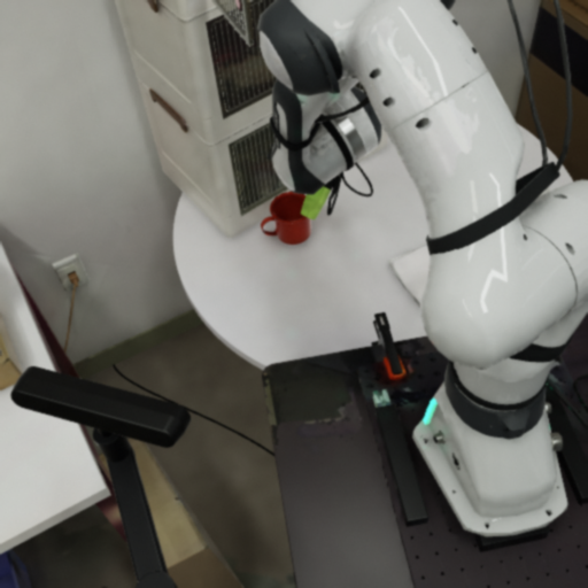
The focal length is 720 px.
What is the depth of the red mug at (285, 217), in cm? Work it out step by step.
Real span: about 10.8 cm
Endpoints: (285, 192), (285, 243)
Span in pixels = 243 - 192 = 51 px
Distance from the camera = focal length * real span / span in pixels = 720 * 10.8 / 51 = 152.5 cm
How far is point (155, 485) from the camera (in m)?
1.55
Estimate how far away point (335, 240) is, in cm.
157.2
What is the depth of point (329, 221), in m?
1.61
